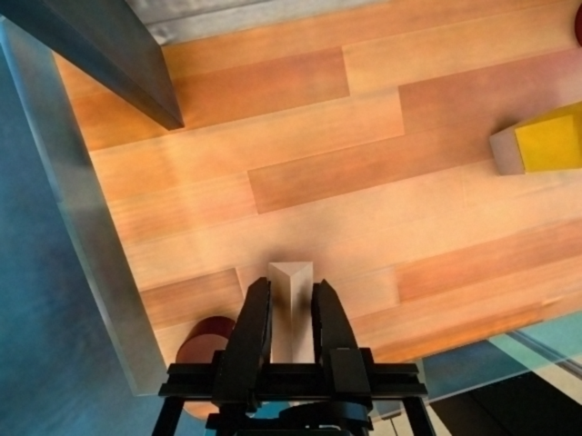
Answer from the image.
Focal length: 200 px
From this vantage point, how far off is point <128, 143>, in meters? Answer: About 0.120 m
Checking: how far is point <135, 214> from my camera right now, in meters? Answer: About 0.126 m
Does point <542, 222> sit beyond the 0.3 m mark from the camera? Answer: No
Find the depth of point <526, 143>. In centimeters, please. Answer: About 12.1 cm
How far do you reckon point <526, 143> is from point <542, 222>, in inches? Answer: About 2.9 in
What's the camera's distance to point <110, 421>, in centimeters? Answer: About 16.4 cm
